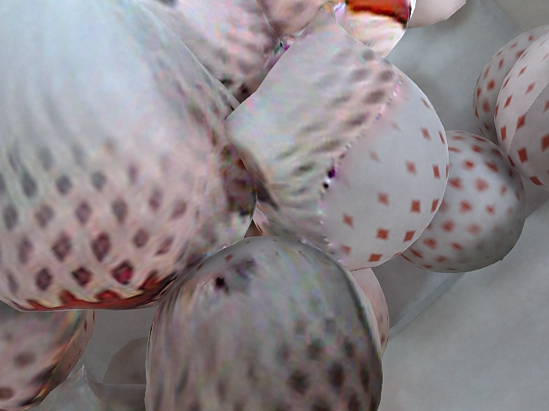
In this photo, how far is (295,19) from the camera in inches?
6.05

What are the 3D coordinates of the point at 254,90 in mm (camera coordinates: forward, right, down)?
(162, -7, -42)

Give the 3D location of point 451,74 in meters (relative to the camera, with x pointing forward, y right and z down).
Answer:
(0.243, 0.097, -0.072)

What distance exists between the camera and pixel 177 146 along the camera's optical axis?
0.386ft

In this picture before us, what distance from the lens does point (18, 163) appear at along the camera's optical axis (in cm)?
10.7

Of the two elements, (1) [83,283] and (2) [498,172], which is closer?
(1) [83,283]

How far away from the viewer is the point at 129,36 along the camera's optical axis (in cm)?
11.6

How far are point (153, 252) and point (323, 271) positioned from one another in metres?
0.049

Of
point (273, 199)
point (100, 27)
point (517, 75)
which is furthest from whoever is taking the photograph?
point (517, 75)

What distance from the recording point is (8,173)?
109mm

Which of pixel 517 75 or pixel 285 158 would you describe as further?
pixel 517 75

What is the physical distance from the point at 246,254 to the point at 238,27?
3.08 inches

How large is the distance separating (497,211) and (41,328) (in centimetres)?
16.5

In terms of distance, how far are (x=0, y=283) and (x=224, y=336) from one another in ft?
0.202

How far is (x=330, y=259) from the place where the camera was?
0.142 m

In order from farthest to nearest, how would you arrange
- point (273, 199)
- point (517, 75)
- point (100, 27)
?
point (517, 75) > point (273, 199) > point (100, 27)

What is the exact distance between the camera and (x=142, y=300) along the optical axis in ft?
0.444

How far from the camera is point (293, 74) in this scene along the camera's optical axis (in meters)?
0.131

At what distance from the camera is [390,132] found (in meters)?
0.128

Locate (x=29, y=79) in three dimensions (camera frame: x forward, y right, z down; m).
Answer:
(0.105, -0.057, -0.029)

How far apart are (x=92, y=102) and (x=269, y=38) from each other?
0.077 meters

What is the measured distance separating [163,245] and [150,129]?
0.103 ft
